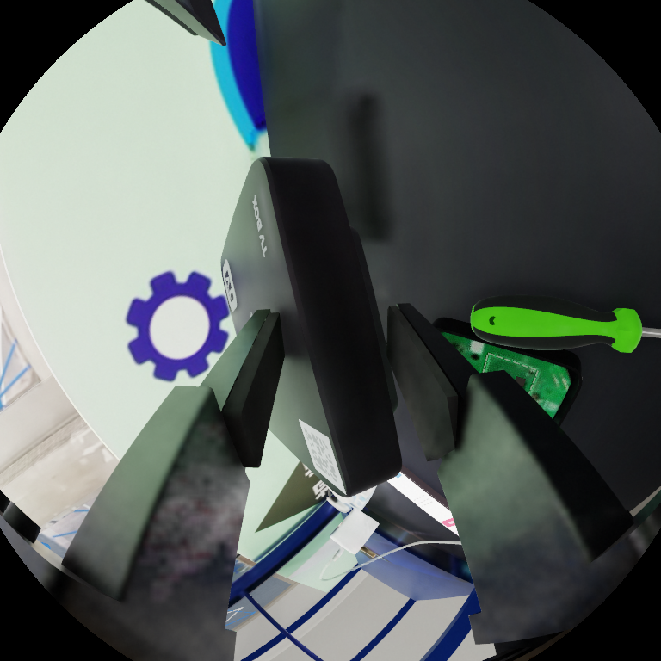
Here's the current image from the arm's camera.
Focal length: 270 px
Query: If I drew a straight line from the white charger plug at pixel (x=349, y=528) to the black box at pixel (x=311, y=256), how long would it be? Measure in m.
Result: 0.454
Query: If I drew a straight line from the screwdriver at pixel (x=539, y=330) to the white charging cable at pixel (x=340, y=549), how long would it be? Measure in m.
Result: 0.437
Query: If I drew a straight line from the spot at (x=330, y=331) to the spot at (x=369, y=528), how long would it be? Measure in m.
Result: 0.444
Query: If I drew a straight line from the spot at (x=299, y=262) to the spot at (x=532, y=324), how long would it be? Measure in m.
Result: 0.114
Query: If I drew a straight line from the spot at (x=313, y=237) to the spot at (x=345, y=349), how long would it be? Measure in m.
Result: 0.029
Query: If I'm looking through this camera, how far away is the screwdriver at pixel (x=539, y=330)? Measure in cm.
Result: 10.1
